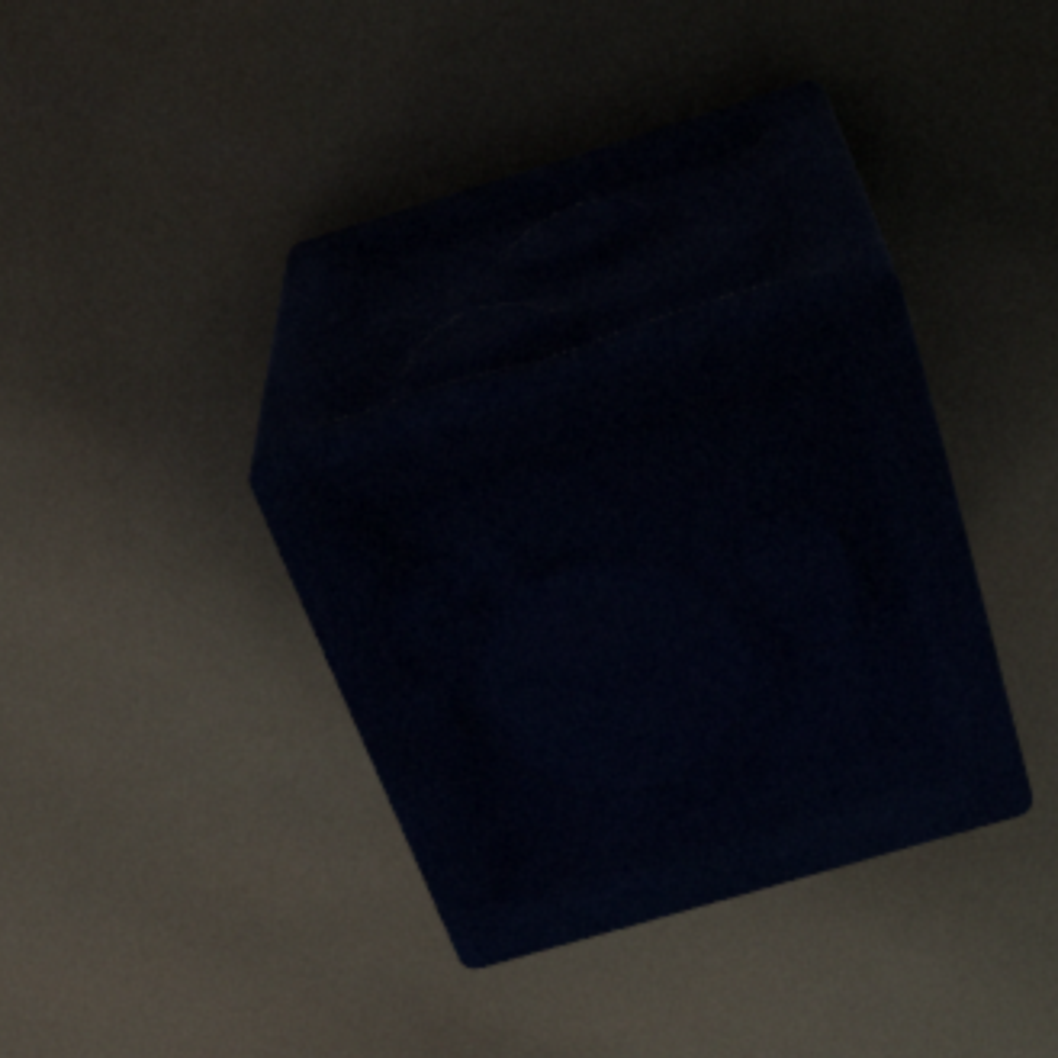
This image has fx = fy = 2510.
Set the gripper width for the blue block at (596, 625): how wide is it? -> 5.4 centimetres
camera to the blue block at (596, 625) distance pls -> 21.0 centimetres
